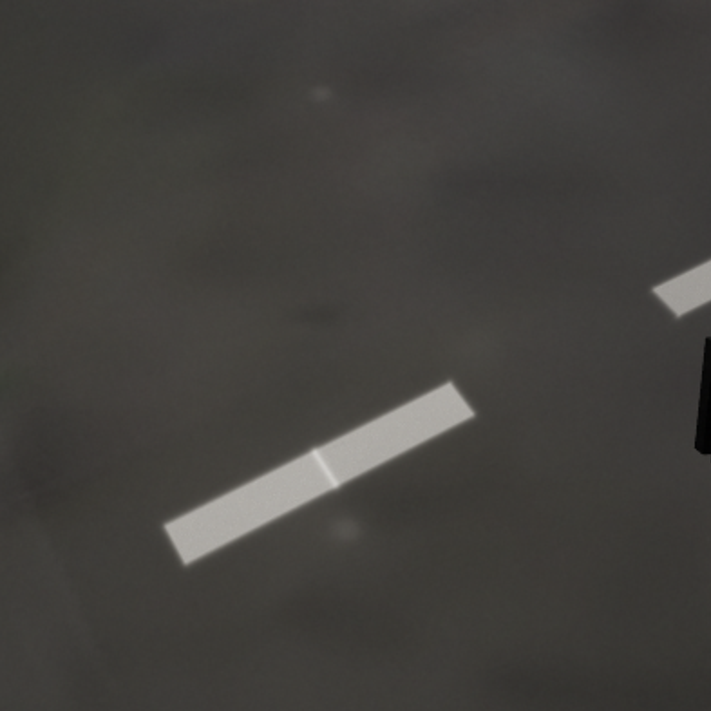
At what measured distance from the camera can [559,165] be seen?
893 millimetres

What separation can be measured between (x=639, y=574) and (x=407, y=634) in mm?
173

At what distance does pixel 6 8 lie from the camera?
3.184ft

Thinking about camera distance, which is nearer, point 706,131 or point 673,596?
point 673,596

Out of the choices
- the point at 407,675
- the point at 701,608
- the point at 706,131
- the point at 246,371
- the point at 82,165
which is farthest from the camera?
the point at 706,131

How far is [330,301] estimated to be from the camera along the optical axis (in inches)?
31.12

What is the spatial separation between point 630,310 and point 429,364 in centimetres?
18.0

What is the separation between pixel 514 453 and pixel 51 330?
38.3 centimetres

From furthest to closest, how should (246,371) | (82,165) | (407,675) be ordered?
(82,165)
(246,371)
(407,675)

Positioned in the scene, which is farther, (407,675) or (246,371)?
(246,371)

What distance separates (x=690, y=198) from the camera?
34.64 inches

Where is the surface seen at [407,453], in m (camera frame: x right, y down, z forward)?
(0.039, 0.075, 0.717)

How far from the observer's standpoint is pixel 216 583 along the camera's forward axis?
64.9 centimetres

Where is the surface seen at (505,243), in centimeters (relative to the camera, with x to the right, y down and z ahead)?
(13.0, -9.7, 83.7)

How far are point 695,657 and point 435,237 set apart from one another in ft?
1.297

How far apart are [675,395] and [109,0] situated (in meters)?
0.686

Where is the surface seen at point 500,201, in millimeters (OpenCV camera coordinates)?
(129, -137, 864)

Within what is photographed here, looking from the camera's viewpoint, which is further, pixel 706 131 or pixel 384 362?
pixel 706 131

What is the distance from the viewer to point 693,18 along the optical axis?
3.345ft

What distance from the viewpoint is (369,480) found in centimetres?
70.2

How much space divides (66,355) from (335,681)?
334 mm

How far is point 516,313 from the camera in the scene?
796mm

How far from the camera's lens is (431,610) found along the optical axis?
25.59 inches
